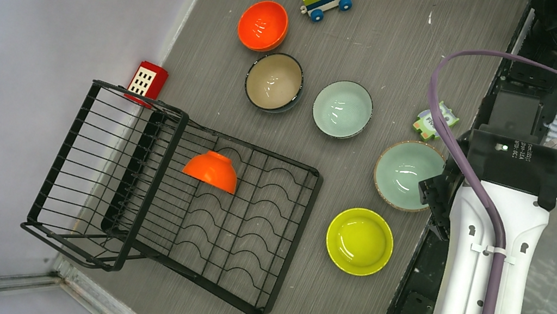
The spot at column 539, row 21 appears at a camera distance of six hundred twenty-one millimetres.
From the viewpoint of this photo, the yellow bowl seen at column 367, row 234 is six hundred seventy-four millimetres away.
The camera depth at the spot at column 237, row 227 is seven hundred sixty-seven millimetres.
The 3D distance between the spot at column 220, row 24 and the light green bowl seen at column 351, row 106 comes to three hundred ninety-six millimetres.
From the look of it, the spot at column 160, row 72 is eight hundred eighty-four millimetres from the camera.
The light green bowl seen at column 351, row 106 has a depth from the camera of seven hundred thirty-six millimetres.
The distance from the camera to the orange bowl seen at column 207, row 171 comes out to six hundred eighty-nine millimetres.
Taking the spot at column 8, row 139 as the reference, the spot at column 184, row 29 is farther away by two hundred twenty millimetres.
